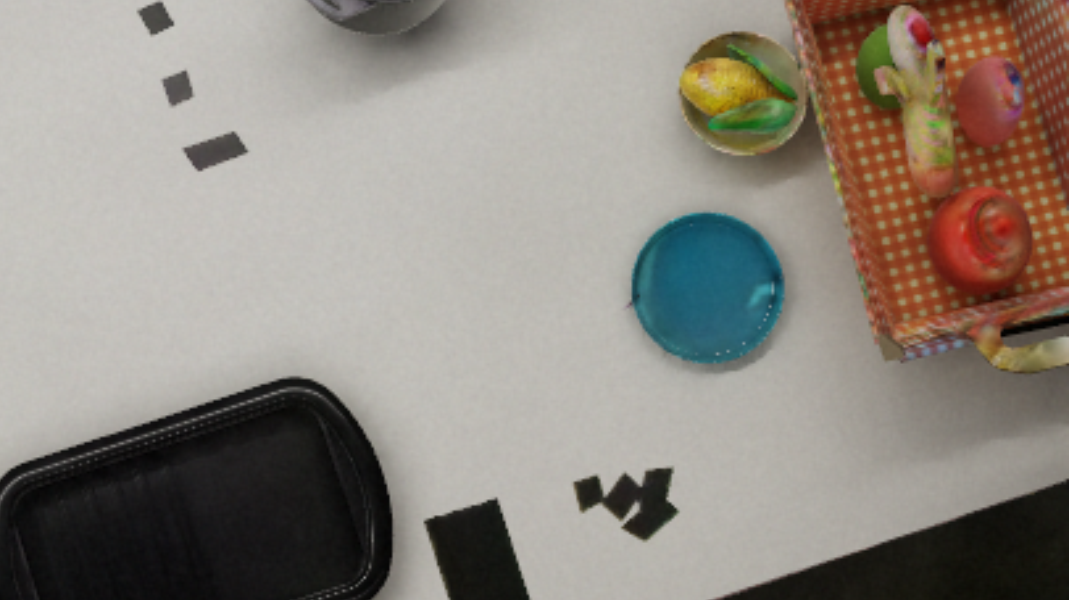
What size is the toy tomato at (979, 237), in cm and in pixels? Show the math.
Actual span ≈ 7.0 cm
Opposite edges: (979, 186), (979, 294)
Apparent span = 294 - 186 = 108 px
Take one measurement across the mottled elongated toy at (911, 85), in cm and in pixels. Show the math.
Actual span ≈ 11.9 cm
Opposite edges: (902, 5), (925, 194)
Apparent span = √((925 - 902)² + (194 - 5)²) = 190 px
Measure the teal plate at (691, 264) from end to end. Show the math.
Actual span ≈ 9.8 cm
Opposite edges: (631, 288), (783, 288)
Apparent span = 783 - 631 = 152 px
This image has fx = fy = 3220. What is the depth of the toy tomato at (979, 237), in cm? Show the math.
Depth = focal length · actual span / apparent span = 3220 · 7.0 / 108 = 208.7 cm
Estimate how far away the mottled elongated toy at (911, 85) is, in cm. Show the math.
Depth = focal length · actual span / apparent span = 3220 · 11.9 / 190 = 201.7 cm
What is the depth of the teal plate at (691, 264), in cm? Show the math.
Depth = focal length · actual span / apparent span = 3220 · 9.8 / 152 = 207.6 cm
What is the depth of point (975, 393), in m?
2.081
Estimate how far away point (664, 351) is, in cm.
208.6
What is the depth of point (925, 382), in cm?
208.2
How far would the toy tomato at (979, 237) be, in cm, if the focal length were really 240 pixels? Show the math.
Depth = focal length · actual span / apparent span = 240 · 7.0 / 108 = 15.6 cm
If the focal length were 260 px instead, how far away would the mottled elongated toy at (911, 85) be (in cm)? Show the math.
Depth = focal length · actual span / apparent span = 260 · 11.9 / 190 = 16.3 cm
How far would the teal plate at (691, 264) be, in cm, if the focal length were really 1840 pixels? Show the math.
Depth = focal length · actual span / apparent span = 1840 · 9.8 / 152 = 118.6 cm
